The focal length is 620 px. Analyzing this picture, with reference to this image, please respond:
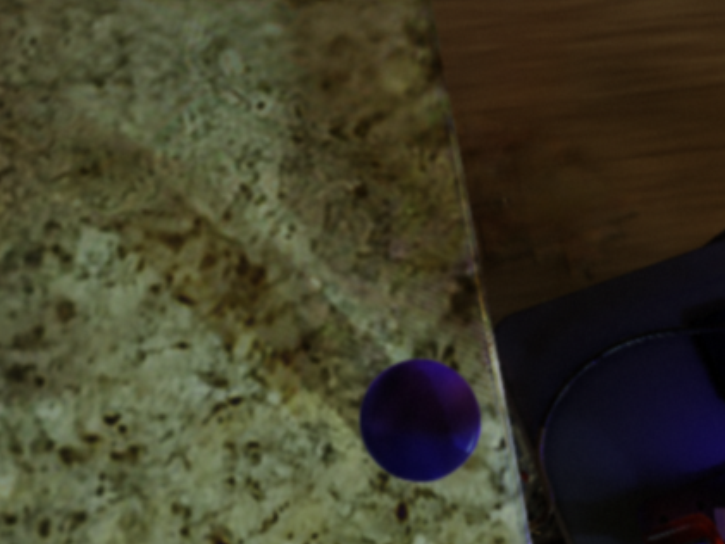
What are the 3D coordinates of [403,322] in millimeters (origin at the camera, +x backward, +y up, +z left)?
(-303, -25, -20)

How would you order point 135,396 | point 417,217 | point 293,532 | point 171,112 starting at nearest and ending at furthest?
point 293,532, point 135,396, point 417,217, point 171,112

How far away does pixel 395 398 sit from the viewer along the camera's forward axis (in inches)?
6.80

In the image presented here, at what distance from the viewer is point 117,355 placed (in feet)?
0.990

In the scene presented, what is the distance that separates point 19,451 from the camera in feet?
0.947

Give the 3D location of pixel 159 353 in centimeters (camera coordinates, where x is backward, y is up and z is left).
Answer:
(-30.1, -4.0, 9.8)

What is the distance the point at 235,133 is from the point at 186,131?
26mm

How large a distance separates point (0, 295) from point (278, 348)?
143 millimetres

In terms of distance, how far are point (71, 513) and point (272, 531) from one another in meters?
0.091

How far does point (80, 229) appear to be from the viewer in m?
0.323

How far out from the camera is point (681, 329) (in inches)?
15.07

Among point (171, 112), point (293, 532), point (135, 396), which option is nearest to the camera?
point (293, 532)

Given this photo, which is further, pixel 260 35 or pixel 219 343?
pixel 260 35

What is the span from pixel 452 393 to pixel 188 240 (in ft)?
0.635

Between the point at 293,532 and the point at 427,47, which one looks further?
the point at 427,47

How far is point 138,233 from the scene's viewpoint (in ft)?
1.056

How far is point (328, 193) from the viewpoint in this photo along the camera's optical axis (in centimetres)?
32.6

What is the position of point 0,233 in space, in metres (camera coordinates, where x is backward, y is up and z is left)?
(-0.324, 0.020, 0.187)

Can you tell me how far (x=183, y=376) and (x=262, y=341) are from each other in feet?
0.133

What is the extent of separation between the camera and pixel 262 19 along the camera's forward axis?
1.189 feet

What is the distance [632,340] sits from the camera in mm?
386

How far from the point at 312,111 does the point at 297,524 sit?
212 millimetres

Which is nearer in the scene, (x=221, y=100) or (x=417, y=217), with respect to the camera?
(x=417, y=217)
